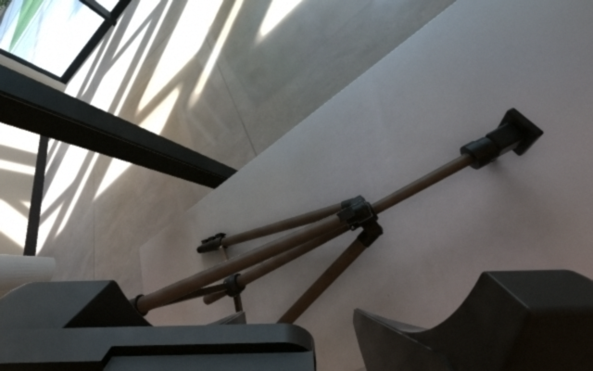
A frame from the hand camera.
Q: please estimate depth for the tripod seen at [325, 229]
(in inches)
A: Approximately 11 inches
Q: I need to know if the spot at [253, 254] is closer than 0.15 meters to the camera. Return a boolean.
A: False
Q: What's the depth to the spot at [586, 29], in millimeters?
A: Approximately 309 millimeters
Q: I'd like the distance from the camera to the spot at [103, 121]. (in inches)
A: Approximately 18 inches
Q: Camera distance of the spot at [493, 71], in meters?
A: Approximately 0.35 meters
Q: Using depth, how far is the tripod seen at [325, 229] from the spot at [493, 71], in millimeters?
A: Approximately 342 millimeters
